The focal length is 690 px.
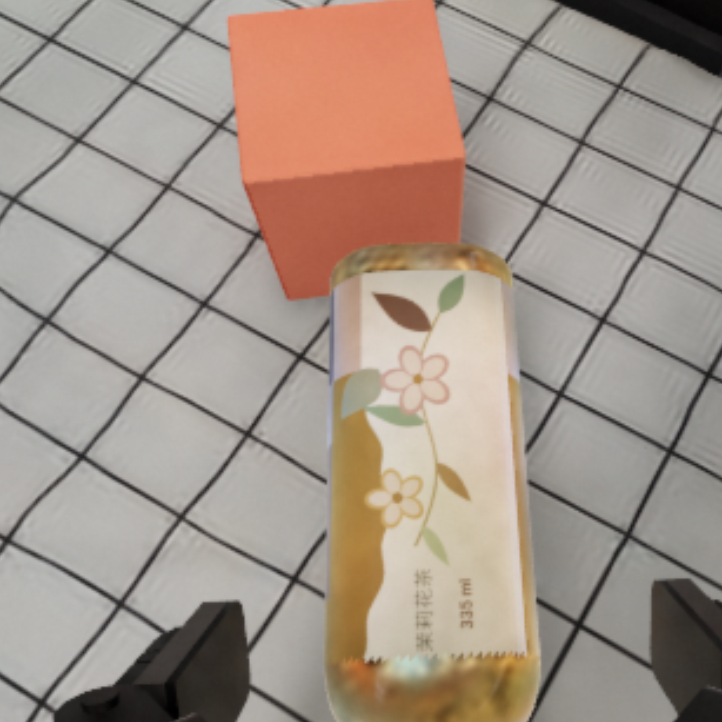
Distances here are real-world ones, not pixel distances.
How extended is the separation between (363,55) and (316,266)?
2.83 inches

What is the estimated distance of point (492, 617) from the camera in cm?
17.2

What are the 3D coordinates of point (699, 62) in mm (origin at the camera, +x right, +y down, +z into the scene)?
(170, -143, 350)

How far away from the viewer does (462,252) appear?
0.23 m

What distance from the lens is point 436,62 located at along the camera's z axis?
0.830ft

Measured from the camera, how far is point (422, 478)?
0.628ft

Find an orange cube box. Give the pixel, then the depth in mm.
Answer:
(363,175), 238 mm

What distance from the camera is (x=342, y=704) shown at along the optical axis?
17.3 centimetres

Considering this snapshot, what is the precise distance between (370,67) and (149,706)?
216 millimetres

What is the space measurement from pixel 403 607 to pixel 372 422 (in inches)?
2.13

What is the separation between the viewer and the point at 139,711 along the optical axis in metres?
0.10

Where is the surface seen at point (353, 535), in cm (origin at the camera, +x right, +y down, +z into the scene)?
(0.0, 4.9, 18.8)

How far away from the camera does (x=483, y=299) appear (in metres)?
0.22

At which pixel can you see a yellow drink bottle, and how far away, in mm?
(398,537), 184 mm

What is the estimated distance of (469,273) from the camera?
22.1cm
